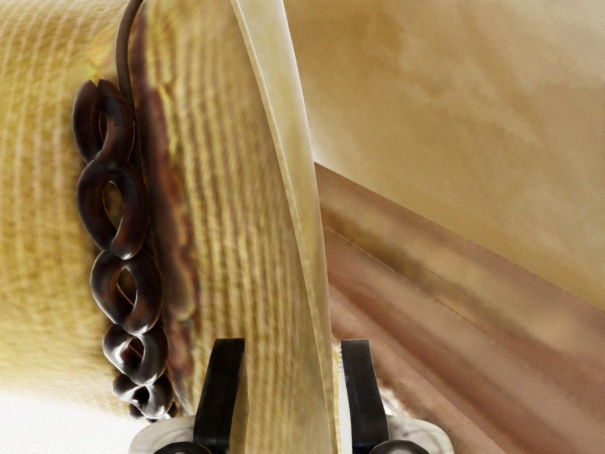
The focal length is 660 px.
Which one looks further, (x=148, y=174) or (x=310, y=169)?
(x=148, y=174)

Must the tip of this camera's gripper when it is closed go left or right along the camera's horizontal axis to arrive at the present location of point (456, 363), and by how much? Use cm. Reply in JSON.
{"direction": "right", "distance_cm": 4.2}

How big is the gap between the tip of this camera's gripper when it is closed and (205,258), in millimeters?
37

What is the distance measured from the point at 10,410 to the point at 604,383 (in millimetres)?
1371

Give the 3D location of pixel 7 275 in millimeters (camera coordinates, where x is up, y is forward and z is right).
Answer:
(-13, 173, -77)

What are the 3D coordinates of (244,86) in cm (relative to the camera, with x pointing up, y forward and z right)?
(3.2, 14.9, -1.3)

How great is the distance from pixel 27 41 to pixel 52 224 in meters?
0.055

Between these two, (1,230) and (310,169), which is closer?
(310,169)

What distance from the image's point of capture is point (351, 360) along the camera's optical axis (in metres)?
0.143

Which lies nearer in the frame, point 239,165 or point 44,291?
point 239,165

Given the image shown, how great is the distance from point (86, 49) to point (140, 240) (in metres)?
0.058

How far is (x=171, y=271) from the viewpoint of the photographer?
0.174 meters

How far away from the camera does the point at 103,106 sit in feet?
0.539

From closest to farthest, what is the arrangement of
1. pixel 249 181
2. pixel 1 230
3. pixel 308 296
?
pixel 308 296 → pixel 249 181 → pixel 1 230

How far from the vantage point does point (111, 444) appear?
1423mm

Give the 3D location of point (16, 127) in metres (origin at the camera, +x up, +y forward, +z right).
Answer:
(0.026, 0.172, -0.075)

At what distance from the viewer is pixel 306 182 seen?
0.116 meters

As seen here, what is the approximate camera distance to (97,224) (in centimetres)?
16.5

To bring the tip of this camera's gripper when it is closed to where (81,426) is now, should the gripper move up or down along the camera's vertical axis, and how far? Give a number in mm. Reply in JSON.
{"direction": "down", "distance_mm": 381}

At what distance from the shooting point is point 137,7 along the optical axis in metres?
0.181

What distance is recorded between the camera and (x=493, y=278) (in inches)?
7.02

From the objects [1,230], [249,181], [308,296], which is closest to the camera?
[308,296]

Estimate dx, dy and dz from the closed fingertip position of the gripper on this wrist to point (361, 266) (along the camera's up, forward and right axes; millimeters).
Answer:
(22, 61, 21)

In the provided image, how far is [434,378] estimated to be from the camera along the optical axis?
0.169m

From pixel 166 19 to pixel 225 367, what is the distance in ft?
0.292

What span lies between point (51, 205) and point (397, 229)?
10.5cm

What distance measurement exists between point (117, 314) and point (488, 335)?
0.097m
